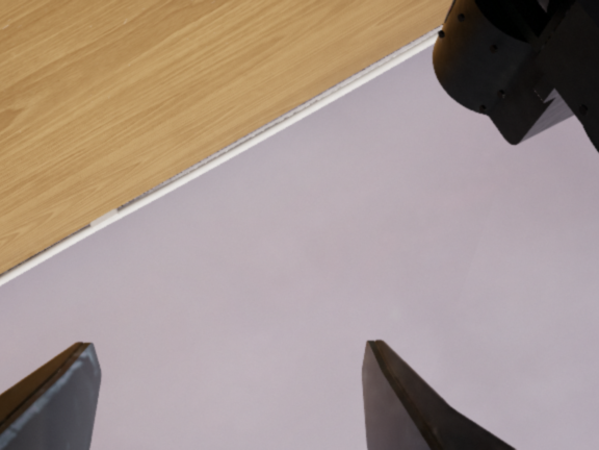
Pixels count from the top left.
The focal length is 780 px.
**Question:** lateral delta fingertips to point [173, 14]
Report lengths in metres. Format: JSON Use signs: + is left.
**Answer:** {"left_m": 0.059}

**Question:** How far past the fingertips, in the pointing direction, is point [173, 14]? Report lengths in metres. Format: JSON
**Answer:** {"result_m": 0.389}

